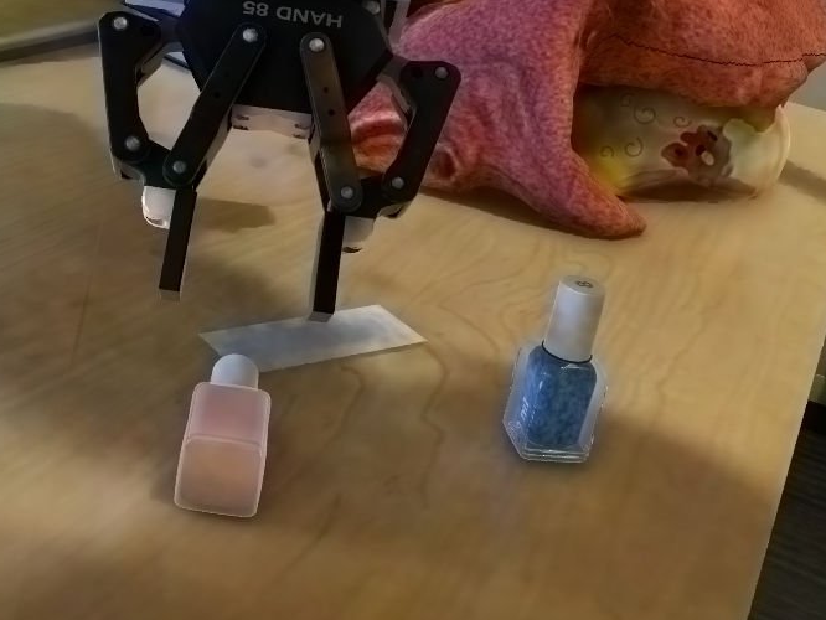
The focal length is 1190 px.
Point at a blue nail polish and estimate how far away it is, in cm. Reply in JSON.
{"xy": [556, 419], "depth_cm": 44.2}
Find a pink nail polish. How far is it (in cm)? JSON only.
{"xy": [215, 465], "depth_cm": 37.9}
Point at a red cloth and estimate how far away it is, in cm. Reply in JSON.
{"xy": [517, 31], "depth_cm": 67.8}
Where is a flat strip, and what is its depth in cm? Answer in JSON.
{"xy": [351, 329], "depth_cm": 51.9}
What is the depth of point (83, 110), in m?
0.75
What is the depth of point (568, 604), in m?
0.37
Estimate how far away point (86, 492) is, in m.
0.39
